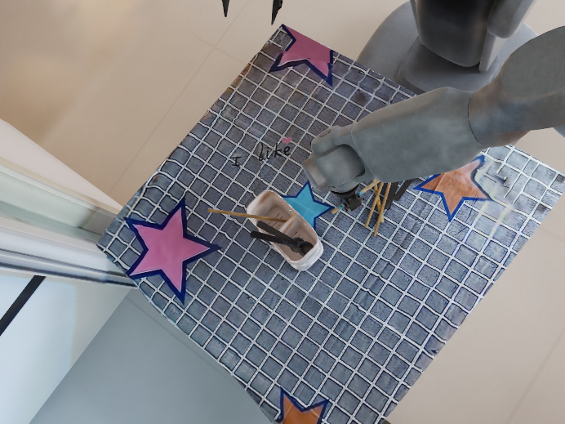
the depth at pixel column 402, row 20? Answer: Pixel column 402, row 20 sits about 1.468 m away.
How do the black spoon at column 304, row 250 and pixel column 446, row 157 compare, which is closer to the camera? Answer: Should be pixel column 446, row 157.
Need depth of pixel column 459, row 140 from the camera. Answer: Maybe 0.560 m.
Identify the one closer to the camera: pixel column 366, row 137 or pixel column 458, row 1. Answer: Pixel column 366, row 137 is the nearer one.
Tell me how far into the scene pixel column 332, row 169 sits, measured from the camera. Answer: I'd say 0.718 m.
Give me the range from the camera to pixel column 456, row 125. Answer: 0.552 m, roughly.
